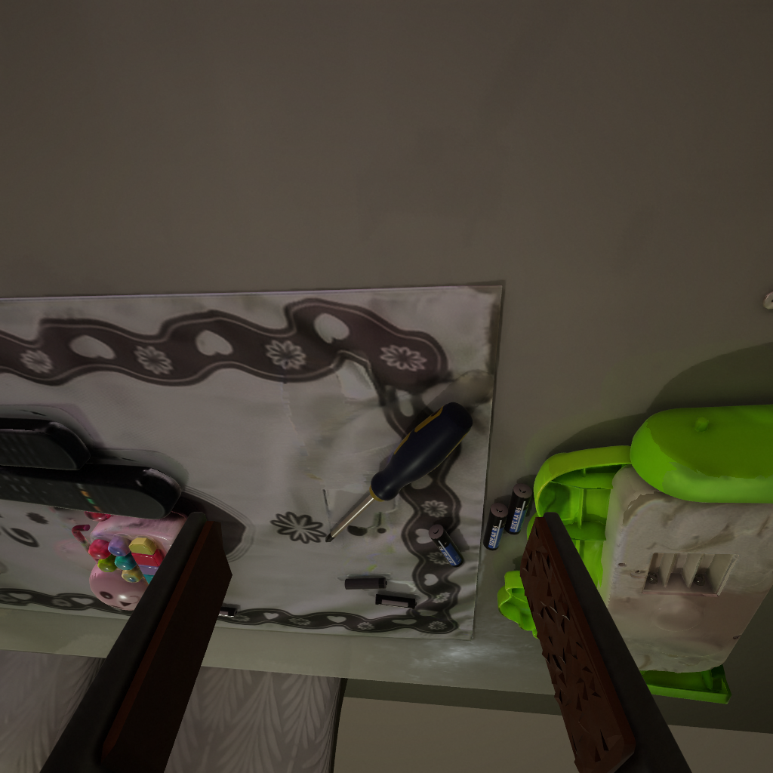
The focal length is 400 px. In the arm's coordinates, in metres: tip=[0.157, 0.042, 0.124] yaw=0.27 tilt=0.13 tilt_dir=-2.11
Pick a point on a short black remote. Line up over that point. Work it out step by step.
Short black remote: at (24, 441)
Going straight down, the gripper lands at: (405, 308)
Offset right in the image ≈ -0.290 m
Offset up in the image ≈ -0.118 m
Image right, in the arm's axes = (cos(yaw), sin(yaw)) = (cos(0.27), sin(0.27)) = (0.964, 0.267)
Image up, in the arm's axes = (-sin(yaw), cos(yaw)) = (-0.267, 0.964)
Move = offset right × image right + offset up × image up = -0.290 × (0.964, 0.267) + (-0.118) × (-0.267, 0.964) = (-0.248, -0.191) m
Target = tip + move = (0.157, 0.042) + (-0.248, -0.191) = (-0.091, -0.149) m
Distance to move = √((-0.248)² + (-0.191)²) = 0.313 m
Lined up before the move (within 0.02 m)? 0.313 ≥ 0.02, so no
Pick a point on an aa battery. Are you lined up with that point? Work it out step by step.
Aa battery: at (444, 539)
Going straight down, the gripper lands at: (405, 308)
Offset right in the image ≈ 0.040 m
Offset up in the image ≈ -0.208 m
Image right, in the arm's axes = (cos(yaw), sin(yaw)) = (cos(0.27), sin(0.27)) = (0.964, 0.267)
Image up, in the arm's axes = (-sin(yaw), cos(yaw)) = (-0.267, 0.964)
Move = offset right × image right + offset up × image up = 0.040 × (0.964, 0.267) + (-0.208) × (-0.267, 0.964) = (0.094, -0.190) m
Target = tip + move = (0.157, 0.042) + (0.094, -0.190) = (0.251, -0.148) m
Distance to move = √(0.094² + (-0.190)²) = 0.212 m
Lined up (within 0.02 m)? 0.212 ≥ 0.02, so no
